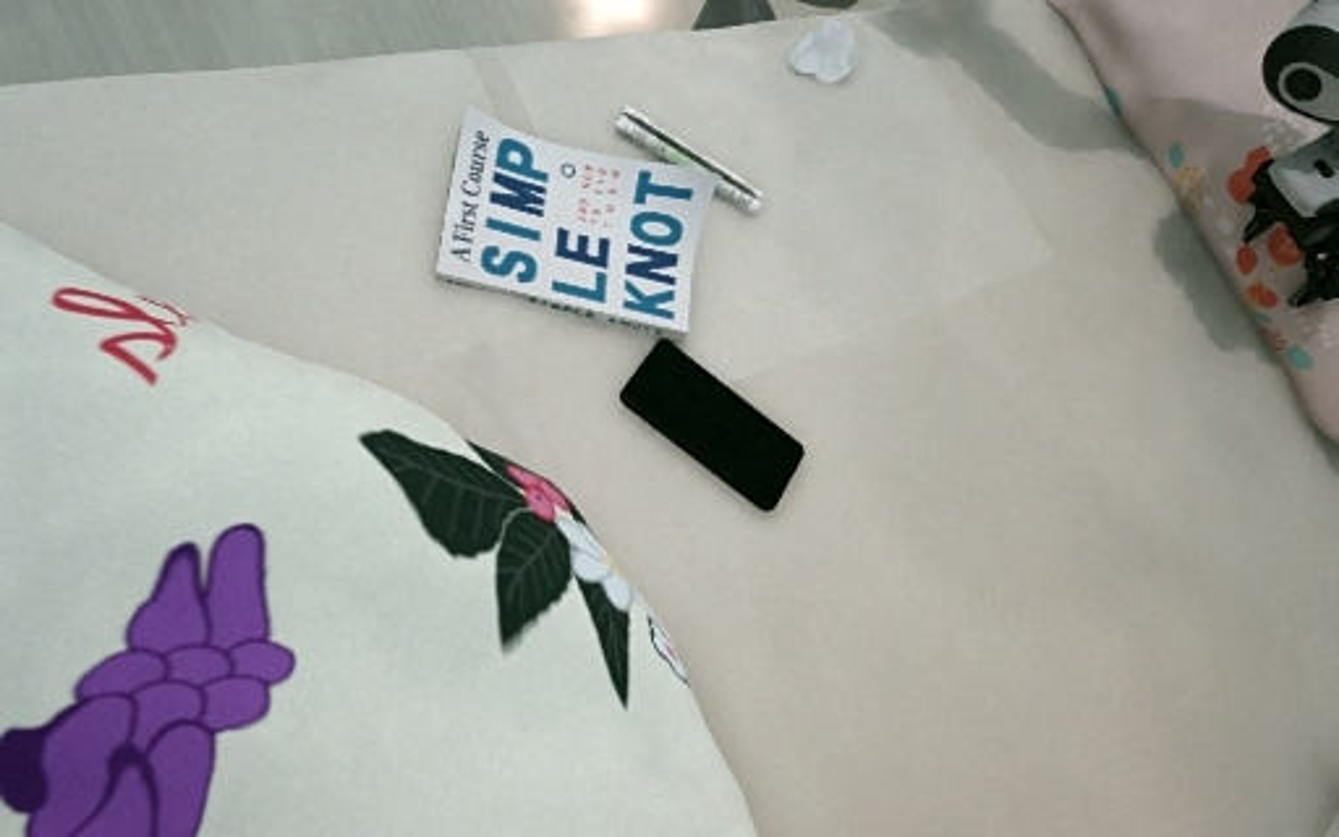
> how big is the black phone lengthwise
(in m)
I'd put the black phone at 0.152 m.
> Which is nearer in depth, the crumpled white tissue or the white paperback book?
It looks like the white paperback book is nearer.
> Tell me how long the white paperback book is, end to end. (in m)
I make the white paperback book about 0.204 m.
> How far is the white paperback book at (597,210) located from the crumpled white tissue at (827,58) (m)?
Around 0.385 m.
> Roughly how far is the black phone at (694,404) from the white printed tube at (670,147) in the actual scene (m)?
I'd say 0.249 m.
